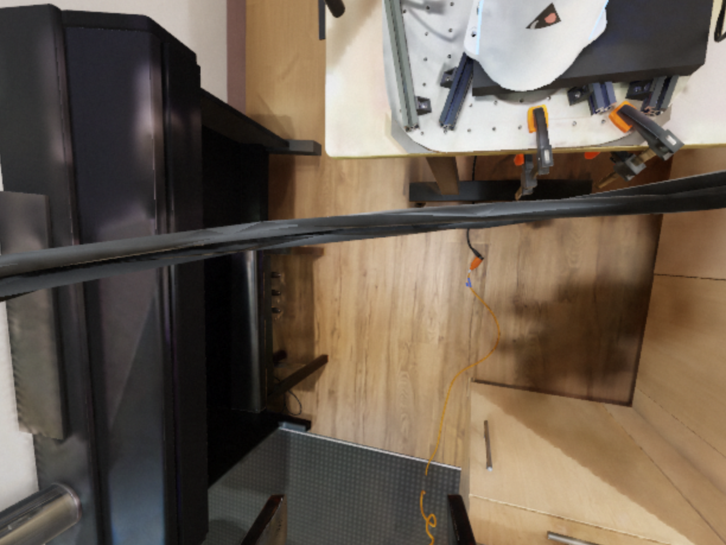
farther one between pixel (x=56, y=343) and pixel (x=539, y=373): Pixel (x=539, y=373).
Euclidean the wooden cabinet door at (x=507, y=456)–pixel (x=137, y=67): 1255 millimeters.
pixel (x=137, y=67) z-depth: 744 millimeters.
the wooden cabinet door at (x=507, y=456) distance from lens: 664 millimeters.
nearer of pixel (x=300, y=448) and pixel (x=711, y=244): Pixel (x=711, y=244).
